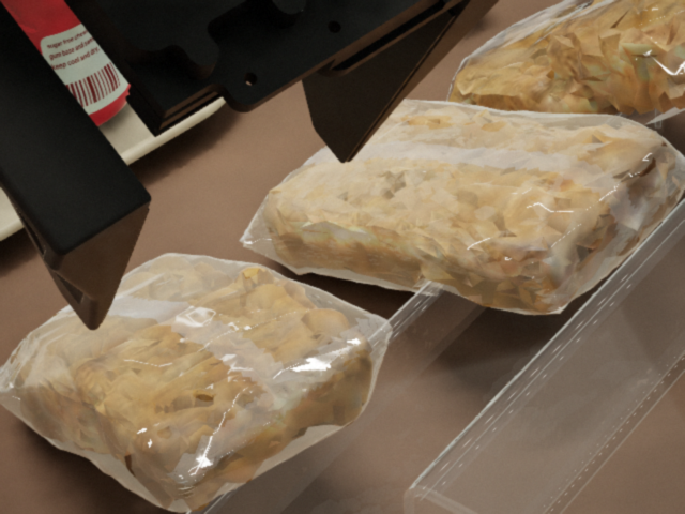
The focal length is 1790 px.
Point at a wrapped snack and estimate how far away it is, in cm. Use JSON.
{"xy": [232, 380], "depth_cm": 42.3}
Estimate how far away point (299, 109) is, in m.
0.603
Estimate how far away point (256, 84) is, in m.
0.314
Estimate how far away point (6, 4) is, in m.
0.562
